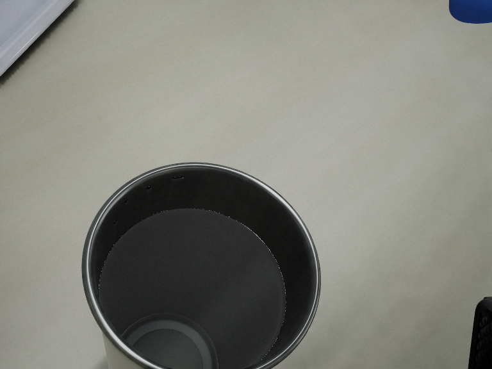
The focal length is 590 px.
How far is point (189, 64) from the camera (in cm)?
47.5
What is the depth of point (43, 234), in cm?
37.1
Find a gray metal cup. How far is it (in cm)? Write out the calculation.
Location: (145, 276)
Opposite edges: (81, 265), (319, 265)
Apparent size = 319 - 81 = 238 px
Actual size ≈ 9.1 cm
Distance from the camera = focal length * actual size / apparent size = 590 * 9.1 / 238 = 22.6 cm
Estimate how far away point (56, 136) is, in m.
0.411
